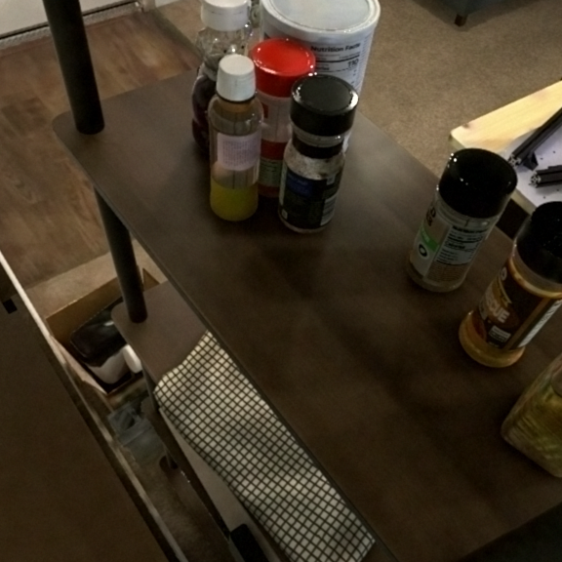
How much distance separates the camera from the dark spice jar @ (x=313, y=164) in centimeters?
46.7 cm
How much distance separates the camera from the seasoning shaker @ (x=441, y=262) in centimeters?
47.2 cm
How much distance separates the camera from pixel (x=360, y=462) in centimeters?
40.0 cm
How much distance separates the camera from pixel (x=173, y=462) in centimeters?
138.3 cm
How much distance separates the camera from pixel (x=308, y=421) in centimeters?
41.7 cm
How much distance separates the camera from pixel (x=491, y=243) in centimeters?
54.4 cm
